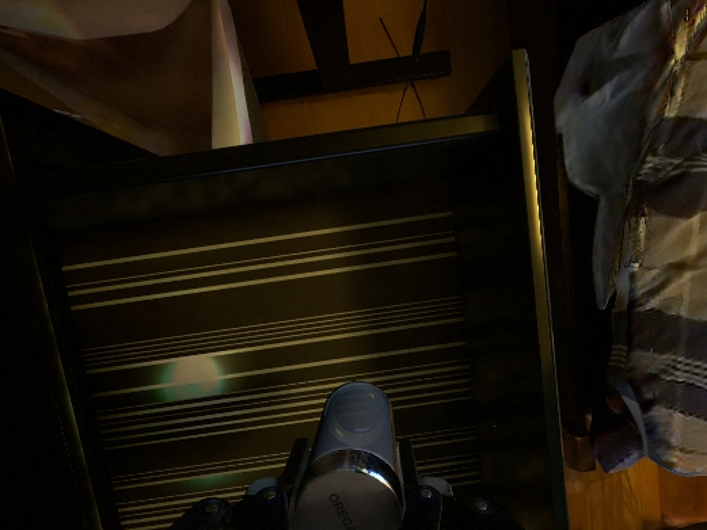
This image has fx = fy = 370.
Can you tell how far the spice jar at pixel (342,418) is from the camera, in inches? Approx. 7.1 inches.
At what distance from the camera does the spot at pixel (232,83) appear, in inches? Approx. 24.4 inches.
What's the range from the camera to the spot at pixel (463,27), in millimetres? Approx. 1095 millimetres.
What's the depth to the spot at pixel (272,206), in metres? Approx. 0.359 metres.
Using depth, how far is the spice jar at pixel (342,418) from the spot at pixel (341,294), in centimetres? Approx. 18.7 centimetres.
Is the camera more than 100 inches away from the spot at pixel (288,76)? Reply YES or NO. NO.
